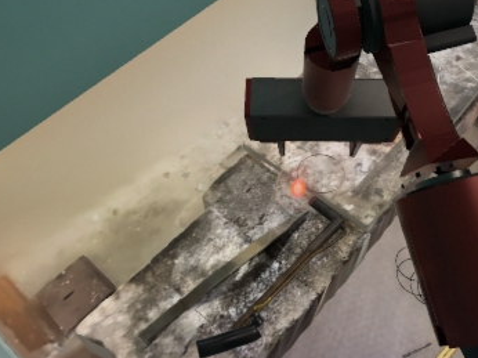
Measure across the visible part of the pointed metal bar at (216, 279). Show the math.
Actual span ≈ 23.2 cm
Edges: (141, 340), (304, 211)
Span in pixels = √((304 - 141)² + (340 - 211)²) = 208 px
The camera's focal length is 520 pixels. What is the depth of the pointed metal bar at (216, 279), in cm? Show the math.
Depth = focal length · actual span / span in pixels = 520 · 23.2 / 208 = 58.0 cm
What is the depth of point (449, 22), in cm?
37.4
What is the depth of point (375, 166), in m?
0.679
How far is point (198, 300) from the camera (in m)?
0.568
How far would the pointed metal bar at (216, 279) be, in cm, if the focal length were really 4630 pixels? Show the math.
Depth = focal length · actual span / span in pixels = 4630 · 23.2 / 208 = 516.4 cm
